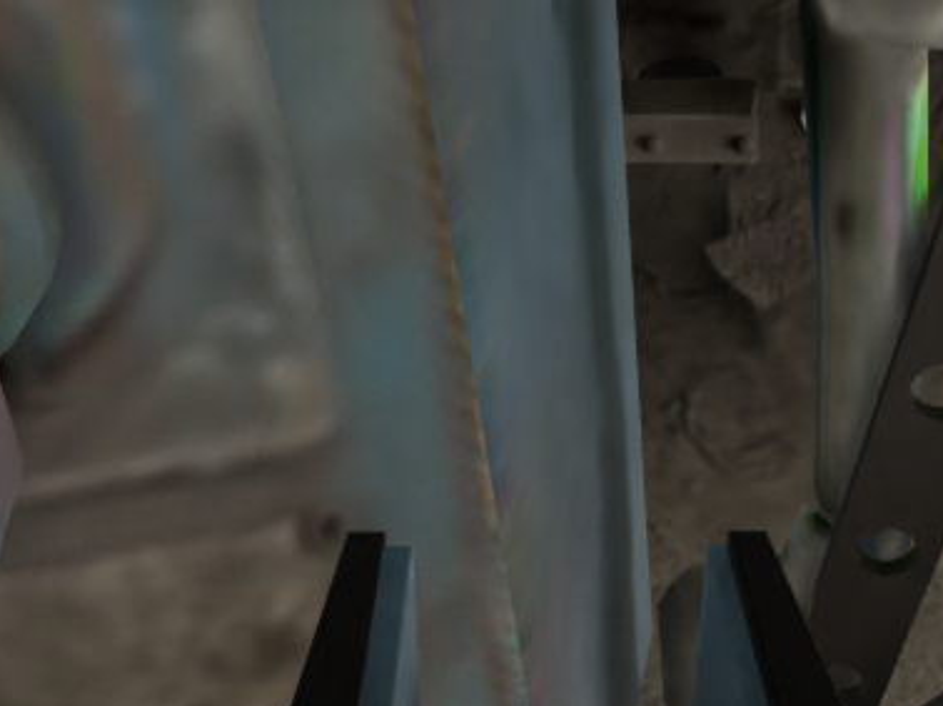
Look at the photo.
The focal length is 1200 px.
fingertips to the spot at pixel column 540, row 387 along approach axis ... 63 millimetres
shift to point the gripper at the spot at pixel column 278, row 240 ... left: 33 millimetres, up: 38 millimetres
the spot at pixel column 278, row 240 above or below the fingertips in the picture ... above
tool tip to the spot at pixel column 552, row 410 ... 70 millimetres
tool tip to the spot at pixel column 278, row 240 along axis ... 28 millimetres
